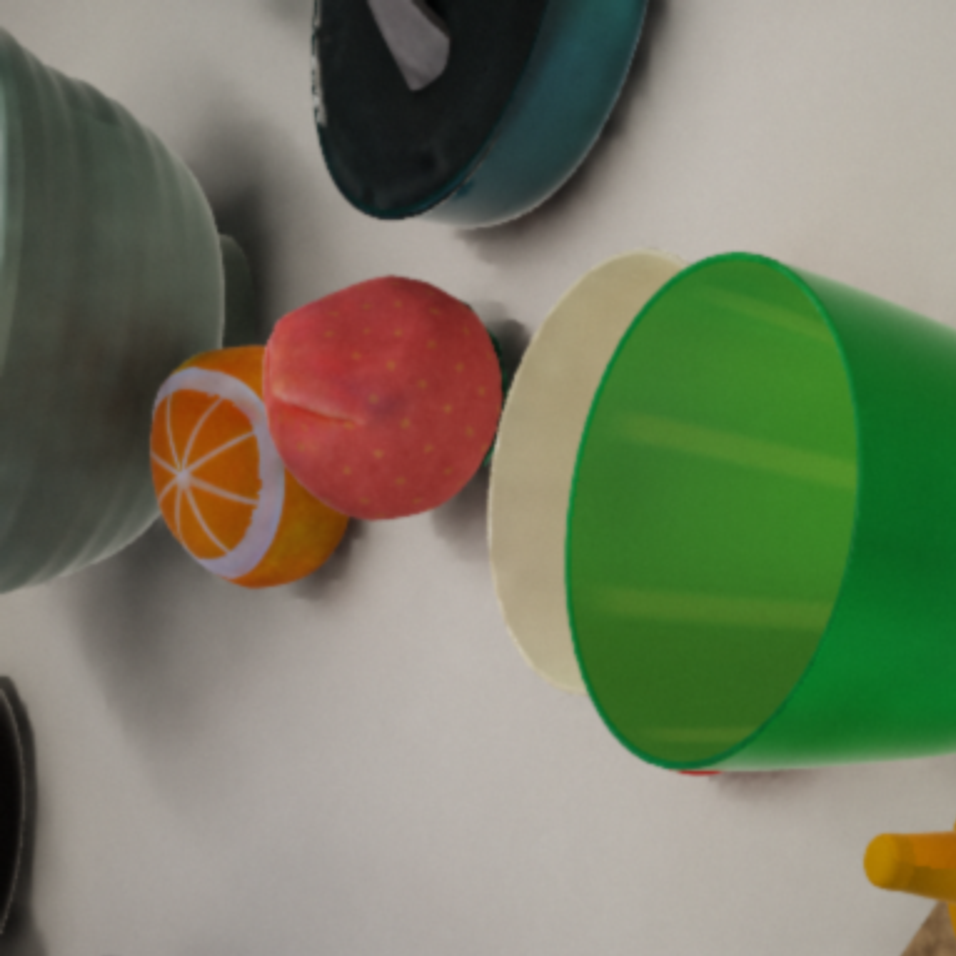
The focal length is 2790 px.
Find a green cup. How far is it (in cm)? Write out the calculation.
Location: (894, 587)
Edge pixels: (888, 299), (888, 761)
Size in pixels = 761 - 299 = 462 px
Actual size ~ 6.7 cm
Depth = focal length * actual size / size in pixels = 2790 * 6.7 / 462 = 40.5 cm
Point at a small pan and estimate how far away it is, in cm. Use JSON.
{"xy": [547, 138], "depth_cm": 59.2}
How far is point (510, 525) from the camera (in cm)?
53.3
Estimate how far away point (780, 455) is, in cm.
45.0
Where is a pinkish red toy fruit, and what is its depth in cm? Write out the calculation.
Location: (388, 353)
Edge pixels: (267, 422), (506, 374)
Size in pixels = sqrt((506 - 267)**2 + (422 - 374)**2) = 244 px
Actual size ~ 5.3 cm
Depth = focal length * actual size / size in pixels = 2790 * 5.3 / 244 = 60.6 cm
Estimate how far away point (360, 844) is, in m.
0.651
